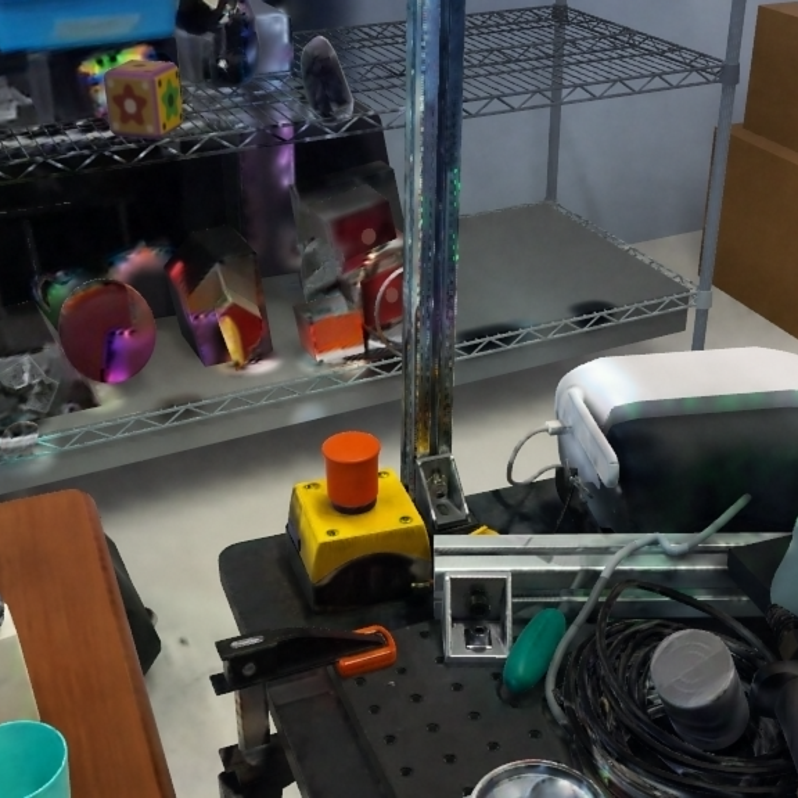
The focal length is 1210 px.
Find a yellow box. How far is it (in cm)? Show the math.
Position in the image: (377, 547)
Edges: (333, 436), (371, 605)
Apparent size = √((371 − 333)² + (605 − 436)²) = 173 px
Physical size ≈ 11.3 cm
Depth = focal length × physical size ÷ apparent size = 1210 × 11.3 ÷ 173 = 79.0 cm
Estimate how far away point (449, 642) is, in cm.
72.0
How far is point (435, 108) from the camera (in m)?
0.762
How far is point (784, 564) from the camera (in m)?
0.692
